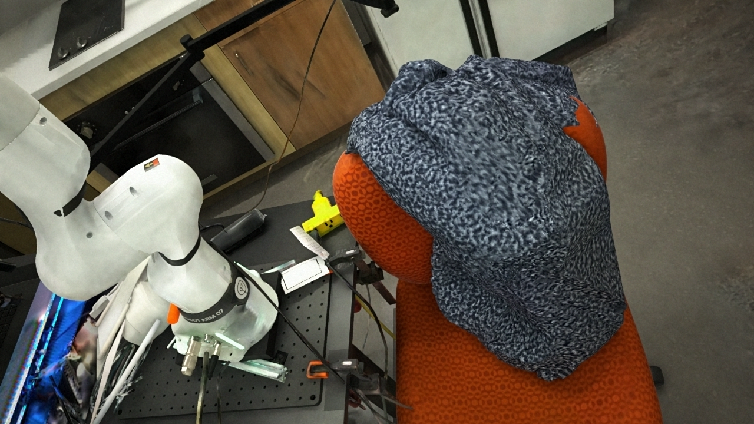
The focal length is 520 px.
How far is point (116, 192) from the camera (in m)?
0.720
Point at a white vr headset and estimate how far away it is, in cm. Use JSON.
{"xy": [148, 322], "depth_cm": 105.2}
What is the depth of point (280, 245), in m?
1.161
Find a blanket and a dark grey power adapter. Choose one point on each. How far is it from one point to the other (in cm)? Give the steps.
Blanket: pixel (537, 271), depth: about 86.2 cm
Dark grey power adapter: pixel (248, 221), depth: about 117.4 cm
Gap in the image plane: about 55.8 cm
Depth gap = 117.4 - 86.2 = 31.2 cm
Straight-line distance = sqrt(gap in the image plane^2 + depth gap^2) = sqrt(55.8^2 + 31.2^2) = 63.9 cm
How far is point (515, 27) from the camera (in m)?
1.914
